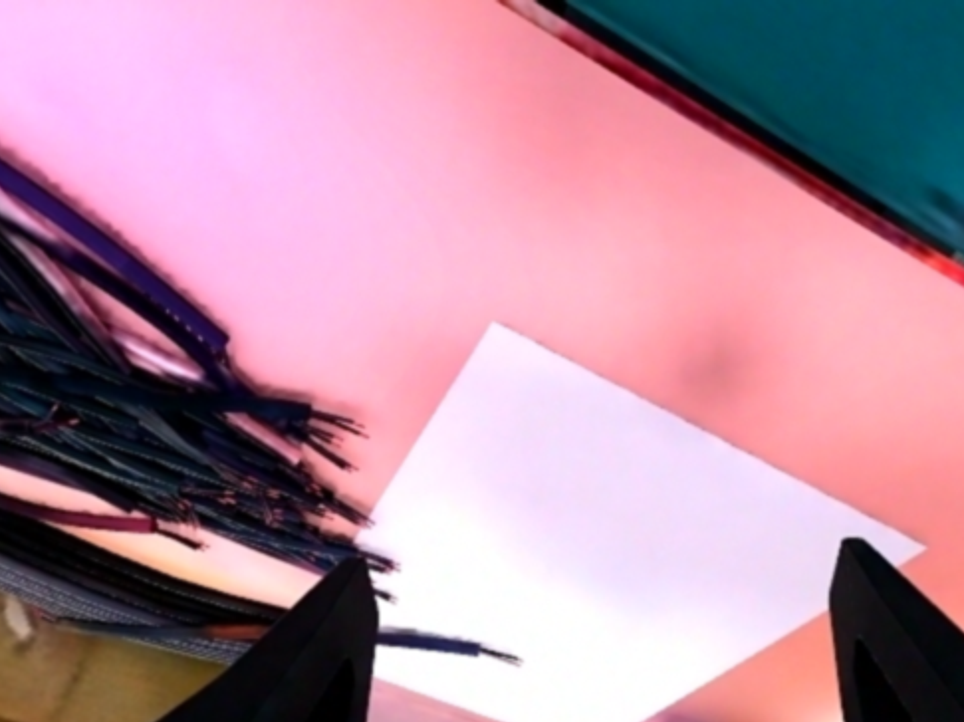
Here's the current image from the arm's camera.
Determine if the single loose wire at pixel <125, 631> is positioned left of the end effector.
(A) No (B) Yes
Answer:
B
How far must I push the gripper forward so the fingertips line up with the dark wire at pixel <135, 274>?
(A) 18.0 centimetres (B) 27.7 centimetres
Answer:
A
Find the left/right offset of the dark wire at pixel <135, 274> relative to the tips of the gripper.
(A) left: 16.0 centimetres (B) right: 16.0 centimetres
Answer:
A
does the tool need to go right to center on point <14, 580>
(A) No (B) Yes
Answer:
A
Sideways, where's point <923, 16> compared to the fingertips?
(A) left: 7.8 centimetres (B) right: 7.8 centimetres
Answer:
B
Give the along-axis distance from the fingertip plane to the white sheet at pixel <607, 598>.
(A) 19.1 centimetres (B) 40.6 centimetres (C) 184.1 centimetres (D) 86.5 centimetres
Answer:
A
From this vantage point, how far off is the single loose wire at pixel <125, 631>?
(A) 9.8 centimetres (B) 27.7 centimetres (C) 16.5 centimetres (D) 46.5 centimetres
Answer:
D
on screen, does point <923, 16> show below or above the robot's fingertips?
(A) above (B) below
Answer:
A
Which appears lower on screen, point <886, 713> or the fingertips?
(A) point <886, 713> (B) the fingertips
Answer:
A
